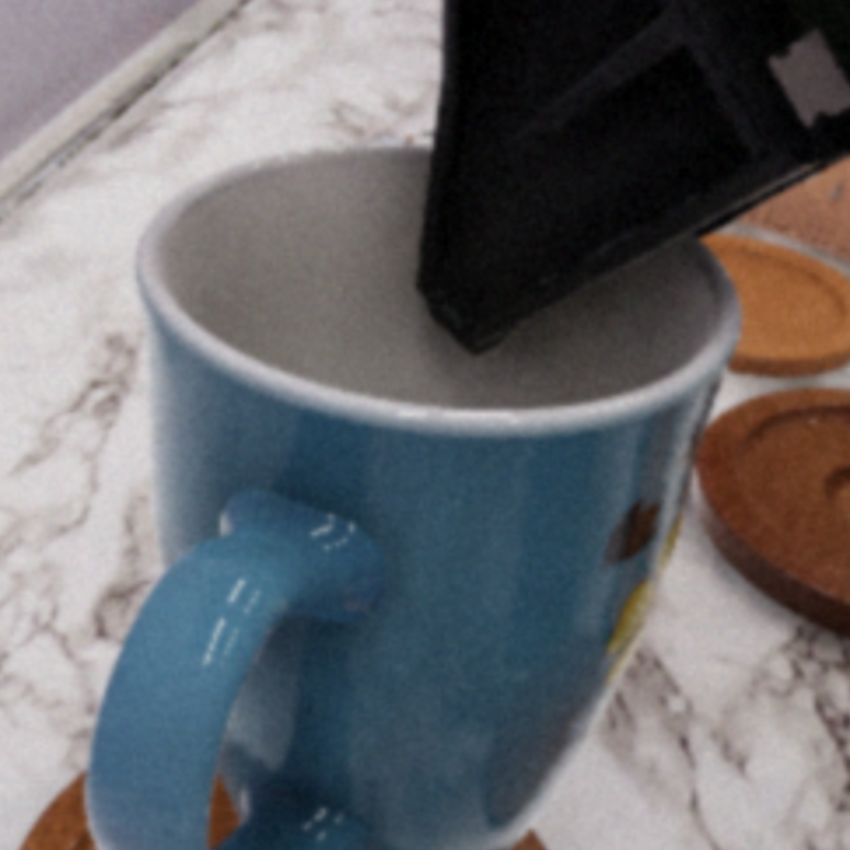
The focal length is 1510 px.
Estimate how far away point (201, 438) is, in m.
0.195
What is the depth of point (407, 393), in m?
0.261
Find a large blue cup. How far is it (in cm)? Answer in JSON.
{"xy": [327, 512], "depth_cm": 18.6}
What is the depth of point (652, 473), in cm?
18.9
